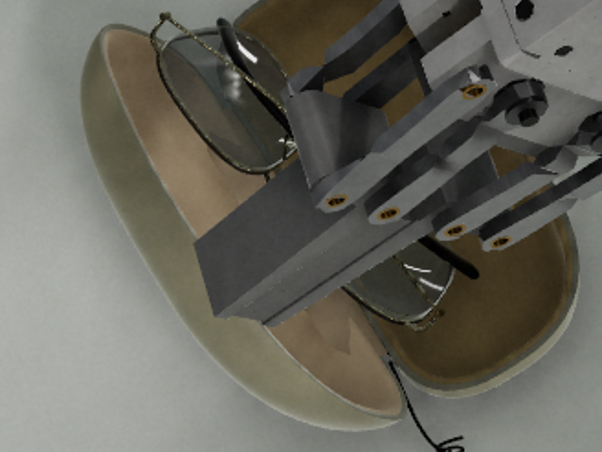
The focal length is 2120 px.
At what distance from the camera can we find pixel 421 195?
1.695ft

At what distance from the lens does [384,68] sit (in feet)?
1.709

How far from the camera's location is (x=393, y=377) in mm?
707

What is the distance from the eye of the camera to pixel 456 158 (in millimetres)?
504

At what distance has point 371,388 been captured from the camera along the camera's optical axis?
0.704 meters

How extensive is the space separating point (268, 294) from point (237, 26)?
0.226m

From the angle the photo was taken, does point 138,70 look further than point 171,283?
Yes

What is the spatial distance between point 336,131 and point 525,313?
0.753 feet

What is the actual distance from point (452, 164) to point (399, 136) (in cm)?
2.5

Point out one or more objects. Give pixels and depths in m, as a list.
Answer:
- thin metal framed glasses (250, 140): 0.741 m

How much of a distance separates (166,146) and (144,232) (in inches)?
3.18

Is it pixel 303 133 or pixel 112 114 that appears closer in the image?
pixel 303 133

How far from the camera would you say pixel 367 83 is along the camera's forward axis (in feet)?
1.719

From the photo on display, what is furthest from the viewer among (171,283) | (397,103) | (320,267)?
(397,103)

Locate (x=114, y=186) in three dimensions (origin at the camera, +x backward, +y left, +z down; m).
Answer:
(-0.686, 0.060, -0.013)

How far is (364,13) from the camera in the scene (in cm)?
77.4

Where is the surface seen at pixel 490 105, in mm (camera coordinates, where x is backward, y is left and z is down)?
(-495, -44, -28)

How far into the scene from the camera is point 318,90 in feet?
1.691
